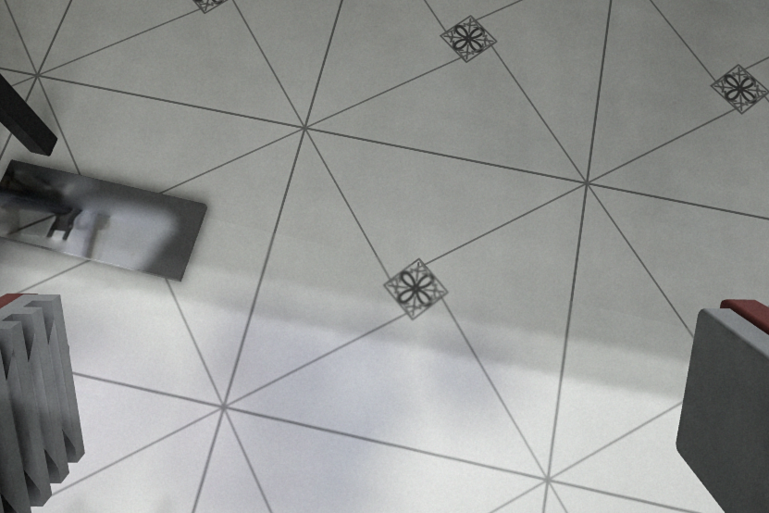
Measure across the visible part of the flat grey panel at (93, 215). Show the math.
True span ≈ 13.3 cm
Edge pixels: (83, 258), (102, 179)
Apparent span = √((102 − 83)² + (258 − 179)²) = 81 px
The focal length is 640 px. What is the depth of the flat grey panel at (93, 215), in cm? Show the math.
Distance = focal length × true span ÷ apparent span = 640 × 13.3 ÷ 81 = 105.1 cm
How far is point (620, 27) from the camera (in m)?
1.137
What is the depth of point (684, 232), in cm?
101.7
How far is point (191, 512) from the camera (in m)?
0.884
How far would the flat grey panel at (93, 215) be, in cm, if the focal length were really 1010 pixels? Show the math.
Distance = focal length × true span ÷ apparent span = 1010 × 13.3 ÷ 81 = 165.8 cm
